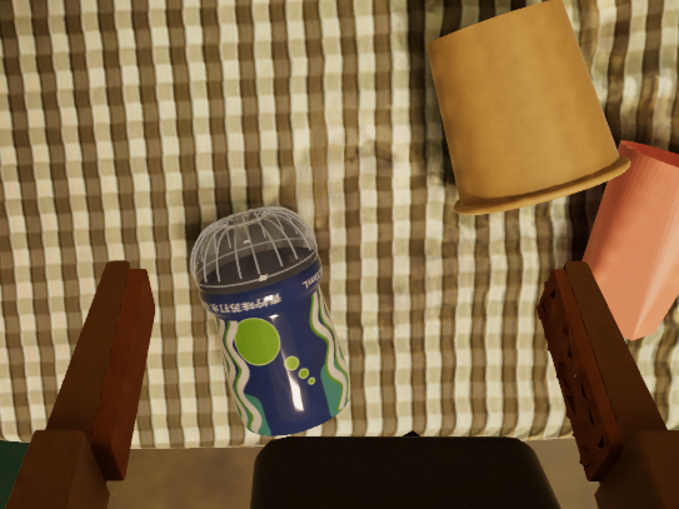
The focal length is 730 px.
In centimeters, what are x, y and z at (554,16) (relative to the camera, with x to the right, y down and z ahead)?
(10.3, -11.4, 34.7)

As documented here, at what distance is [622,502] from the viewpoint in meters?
0.11

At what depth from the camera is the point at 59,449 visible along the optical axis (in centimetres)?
10.1

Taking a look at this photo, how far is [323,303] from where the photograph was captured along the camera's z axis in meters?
0.41

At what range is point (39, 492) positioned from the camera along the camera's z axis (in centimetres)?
9.7

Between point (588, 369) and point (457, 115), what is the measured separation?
262mm

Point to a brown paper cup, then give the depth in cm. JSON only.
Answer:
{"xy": [499, 126], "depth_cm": 35.0}

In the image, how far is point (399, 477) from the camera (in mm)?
57

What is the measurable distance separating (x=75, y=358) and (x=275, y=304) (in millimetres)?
260

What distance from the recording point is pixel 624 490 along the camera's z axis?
0.363 feet

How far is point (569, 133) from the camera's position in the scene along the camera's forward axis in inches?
13.65

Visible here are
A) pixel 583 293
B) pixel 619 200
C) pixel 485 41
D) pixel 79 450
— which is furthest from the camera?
pixel 619 200

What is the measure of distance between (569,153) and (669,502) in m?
0.27

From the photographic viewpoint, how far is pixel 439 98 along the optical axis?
0.38 metres

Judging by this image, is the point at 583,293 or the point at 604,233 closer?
the point at 583,293

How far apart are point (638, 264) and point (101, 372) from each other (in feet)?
1.14

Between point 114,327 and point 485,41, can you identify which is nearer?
point 114,327

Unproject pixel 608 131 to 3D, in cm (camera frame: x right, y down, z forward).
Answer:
(13.3, -6.1, 36.4)
